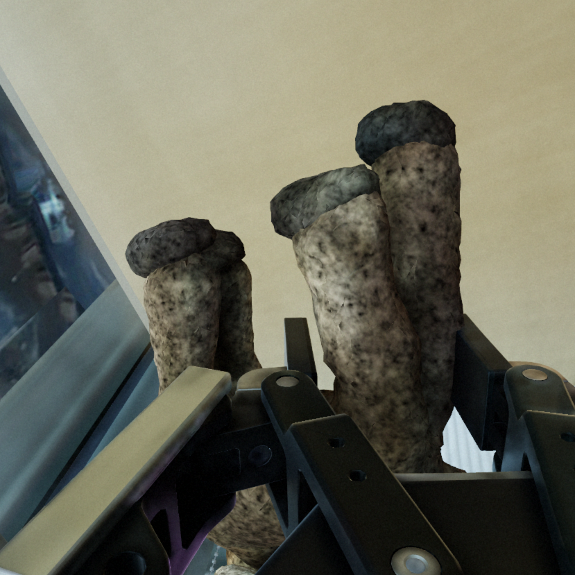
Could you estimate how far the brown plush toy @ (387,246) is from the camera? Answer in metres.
0.137
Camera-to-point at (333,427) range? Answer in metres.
0.098
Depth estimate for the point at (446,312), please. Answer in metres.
0.152
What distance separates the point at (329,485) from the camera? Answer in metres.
0.084
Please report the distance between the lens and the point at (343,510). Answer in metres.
0.079
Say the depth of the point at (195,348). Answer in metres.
0.167
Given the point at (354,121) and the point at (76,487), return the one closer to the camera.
point at (76,487)
